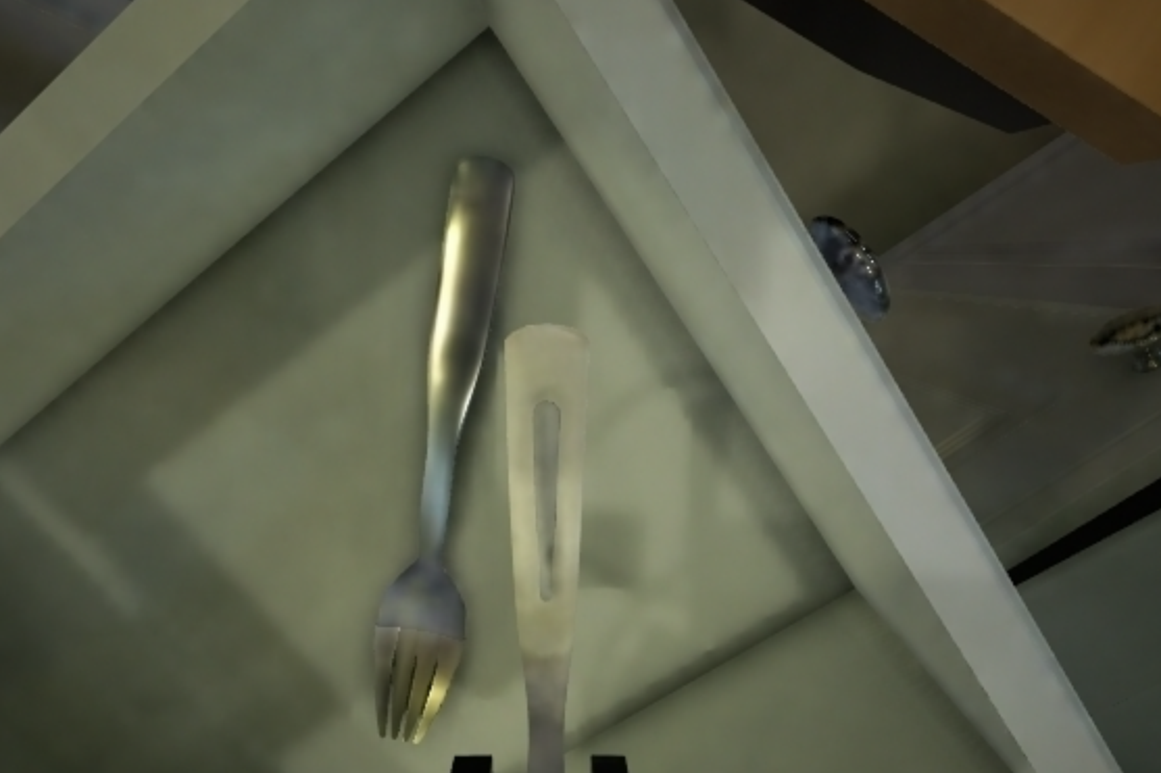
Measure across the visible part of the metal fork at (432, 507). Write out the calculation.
Real size ≈ 20.2 cm
Endpoints: (407, 741), (472, 156)
Apparent size = √((472 − 407)² + (741 − 156)²) = 589 px
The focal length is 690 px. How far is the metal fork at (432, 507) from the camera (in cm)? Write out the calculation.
Depth = focal length × real size / apparent size = 690 × 20.2 / 589 = 23.7 cm
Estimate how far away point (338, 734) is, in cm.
27.7
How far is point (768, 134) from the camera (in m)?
0.866
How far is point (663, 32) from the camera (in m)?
0.095
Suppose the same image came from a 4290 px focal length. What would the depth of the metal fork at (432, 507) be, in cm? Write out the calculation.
Depth = focal length × real size / apparent size = 4290 × 20.2 / 589 = 147.1 cm
